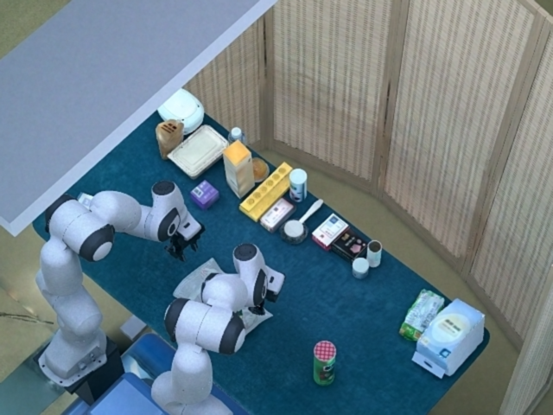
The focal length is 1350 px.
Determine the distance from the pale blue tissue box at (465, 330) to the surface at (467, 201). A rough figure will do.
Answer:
~0.7 m.
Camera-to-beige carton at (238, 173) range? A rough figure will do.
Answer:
~4.4 m.
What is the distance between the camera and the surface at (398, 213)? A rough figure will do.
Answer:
~5.3 m.
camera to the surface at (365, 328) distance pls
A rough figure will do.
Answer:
~4.3 m.
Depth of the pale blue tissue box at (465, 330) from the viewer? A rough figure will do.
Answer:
~4.2 m.
